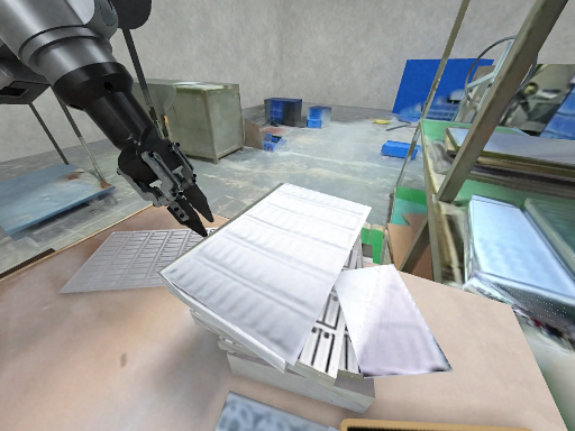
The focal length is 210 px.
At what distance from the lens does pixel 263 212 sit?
0.237m

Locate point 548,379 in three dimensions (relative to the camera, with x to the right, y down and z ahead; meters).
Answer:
(0.313, 0.197, 0.249)

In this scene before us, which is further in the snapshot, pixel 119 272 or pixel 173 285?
pixel 119 272

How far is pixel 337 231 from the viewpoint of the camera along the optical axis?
0.212 m

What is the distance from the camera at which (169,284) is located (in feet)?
0.556

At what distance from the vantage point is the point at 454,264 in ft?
1.300

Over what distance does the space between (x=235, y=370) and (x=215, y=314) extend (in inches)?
3.51

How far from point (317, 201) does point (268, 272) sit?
0.123 meters

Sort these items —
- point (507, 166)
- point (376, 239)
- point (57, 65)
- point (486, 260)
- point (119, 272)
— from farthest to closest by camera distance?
1. point (376, 239)
2. point (507, 166)
3. point (486, 260)
4. point (119, 272)
5. point (57, 65)

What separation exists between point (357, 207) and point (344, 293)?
0.113 m

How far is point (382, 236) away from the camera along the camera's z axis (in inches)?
52.90

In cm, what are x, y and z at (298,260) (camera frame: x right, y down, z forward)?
(0.9, 3.9, 17.9)

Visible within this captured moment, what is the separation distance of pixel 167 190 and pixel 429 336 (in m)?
0.271

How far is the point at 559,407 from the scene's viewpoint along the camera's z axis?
0.228 metres

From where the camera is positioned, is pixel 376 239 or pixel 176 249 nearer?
pixel 176 249

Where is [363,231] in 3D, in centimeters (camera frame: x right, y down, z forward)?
(50.3, 10.8, 137.5)

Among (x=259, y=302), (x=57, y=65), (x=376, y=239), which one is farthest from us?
(x=376, y=239)

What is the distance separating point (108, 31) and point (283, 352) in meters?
0.323

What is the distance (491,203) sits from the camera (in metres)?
0.478

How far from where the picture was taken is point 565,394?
238 millimetres

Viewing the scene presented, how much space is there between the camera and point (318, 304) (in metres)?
0.146

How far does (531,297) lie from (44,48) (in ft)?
2.024

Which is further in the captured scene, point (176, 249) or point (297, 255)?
point (176, 249)
